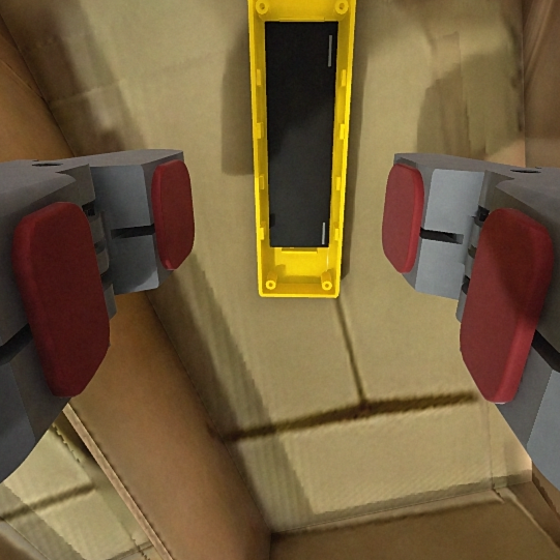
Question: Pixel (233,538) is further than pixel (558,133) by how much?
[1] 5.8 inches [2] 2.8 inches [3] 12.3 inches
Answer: [2] 2.8 inches

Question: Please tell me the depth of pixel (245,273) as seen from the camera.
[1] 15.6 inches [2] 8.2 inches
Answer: [2] 8.2 inches

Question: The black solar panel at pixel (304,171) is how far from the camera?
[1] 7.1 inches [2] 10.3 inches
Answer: [1] 7.1 inches

